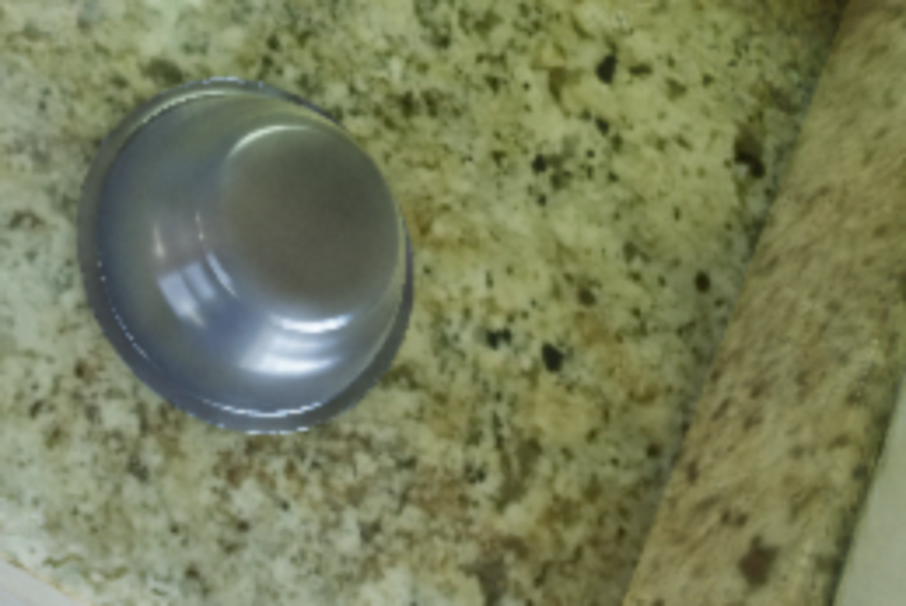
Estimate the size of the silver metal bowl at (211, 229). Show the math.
Actual size ~ 14.0 cm
Opposite edges: (115, 126), (373, 384)
Size in pixels = sqrt((373 - 115)**2 + (384 - 126)**2) = 365 px
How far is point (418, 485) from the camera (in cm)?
53.6
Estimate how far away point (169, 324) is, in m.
0.473
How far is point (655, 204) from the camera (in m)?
0.620
